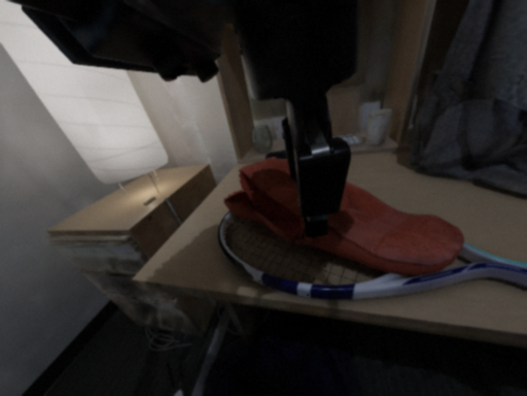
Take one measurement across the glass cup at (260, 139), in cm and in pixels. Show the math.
Real size: about 8.6 cm
Opposite edges: (251, 141), (271, 137)
Size in pixels = sqrt((271 - 251)^2 + (141 - 137)^2) = 20 px
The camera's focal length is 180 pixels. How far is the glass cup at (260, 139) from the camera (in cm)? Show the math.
Depth = focal length * real size / size in pixels = 180 * 8.6 / 20 = 77.4 cm
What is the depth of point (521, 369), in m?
0.643
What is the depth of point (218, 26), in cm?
12.8
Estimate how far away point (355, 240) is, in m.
0.234
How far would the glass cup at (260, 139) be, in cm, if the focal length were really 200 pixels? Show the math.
Depth = focal length * real size / size in pixels = 200 * 8.6 / 20 = 86.0 cm
